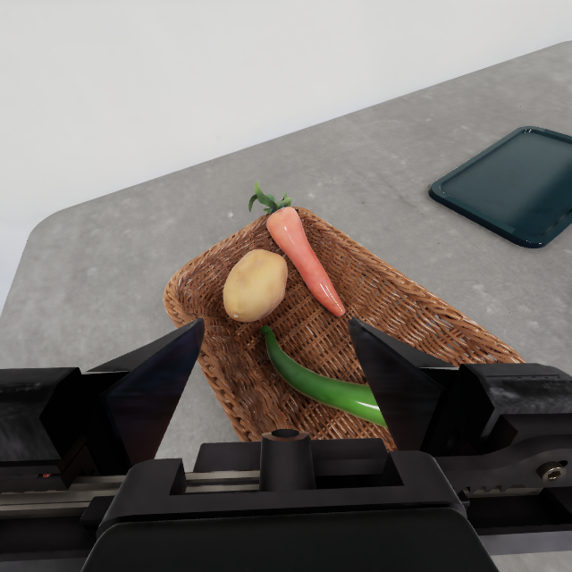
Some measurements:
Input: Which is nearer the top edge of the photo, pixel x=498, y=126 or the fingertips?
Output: pixel x=498, y=126
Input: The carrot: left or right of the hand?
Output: right
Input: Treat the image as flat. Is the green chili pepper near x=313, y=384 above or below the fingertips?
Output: below
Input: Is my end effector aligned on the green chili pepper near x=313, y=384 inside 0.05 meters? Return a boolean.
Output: false
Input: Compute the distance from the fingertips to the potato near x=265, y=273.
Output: 0.094 meters
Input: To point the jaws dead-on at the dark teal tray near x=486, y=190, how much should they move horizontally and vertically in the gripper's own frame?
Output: 0.313 meters right; 0.081 meters up
